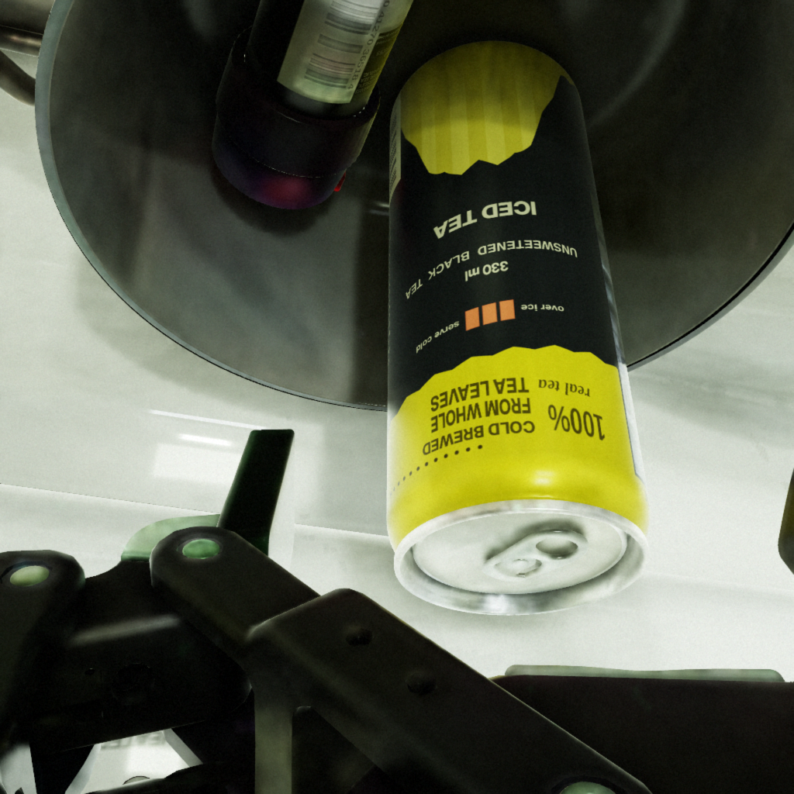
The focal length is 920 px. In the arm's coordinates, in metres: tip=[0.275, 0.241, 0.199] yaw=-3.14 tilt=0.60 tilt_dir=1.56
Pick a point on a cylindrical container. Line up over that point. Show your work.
Cylindrical container: at (281, 130)
Where the gripper would land: (490, 13)
Offset right in the image ~ -0.054 m
Offset up in the image ~ -0.010 m
Image right, in the arm's axes = (cos(yaw), sin(yaw)) = (cos(-3.14), sin(-3.14)) = (-1.000, -0.002)
Image up, in the arm's axes = (-sin(yaw), cos(yaw)) = (0.002, -1.000)
Move = offset right * image right + offset up * image up = -0.054 * (-1.000, -0.002) + (-0.010) * (0.002, -1.000) = (0.054, 0.010) m
Target = tip + move = (0.275, 0.241) + (0.054, 0.010) = (0.329, 0.251) m
Distance to move = sqrt(0.054**2 + 0.010**2) = 0.055 m
Already lined up (within 0.02 m)? 0.055 >= 0.02, so no
